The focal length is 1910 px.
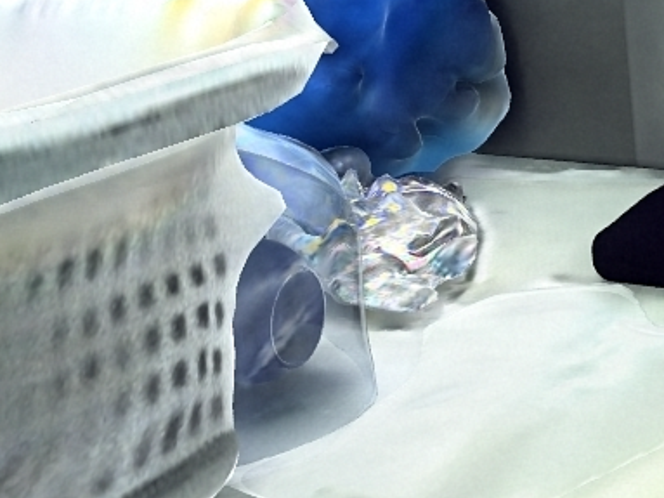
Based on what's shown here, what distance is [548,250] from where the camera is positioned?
0.813 metres

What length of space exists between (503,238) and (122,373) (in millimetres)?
325

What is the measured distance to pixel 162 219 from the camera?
542 millimetres

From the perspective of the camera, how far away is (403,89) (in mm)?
872

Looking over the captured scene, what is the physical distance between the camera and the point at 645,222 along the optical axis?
764 millimetres

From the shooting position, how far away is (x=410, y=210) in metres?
0.807

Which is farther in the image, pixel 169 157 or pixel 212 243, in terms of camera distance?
pixel 212 243

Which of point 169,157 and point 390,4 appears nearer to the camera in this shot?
point 169,157

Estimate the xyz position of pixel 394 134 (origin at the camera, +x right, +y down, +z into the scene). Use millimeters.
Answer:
(28, -52, 860)

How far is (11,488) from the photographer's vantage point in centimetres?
51.7

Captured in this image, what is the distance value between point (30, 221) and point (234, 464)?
5.69 inches

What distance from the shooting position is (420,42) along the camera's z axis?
34.22 inches

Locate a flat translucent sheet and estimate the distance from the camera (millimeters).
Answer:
(567, 401), 629 millimeters

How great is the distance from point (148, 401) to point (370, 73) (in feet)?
1.056

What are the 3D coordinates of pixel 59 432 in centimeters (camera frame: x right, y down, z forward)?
(-7.4, 5.0, 52.4)

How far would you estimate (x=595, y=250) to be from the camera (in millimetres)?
761

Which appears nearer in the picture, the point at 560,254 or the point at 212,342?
the point at 212,342

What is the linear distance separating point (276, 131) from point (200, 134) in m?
0.326
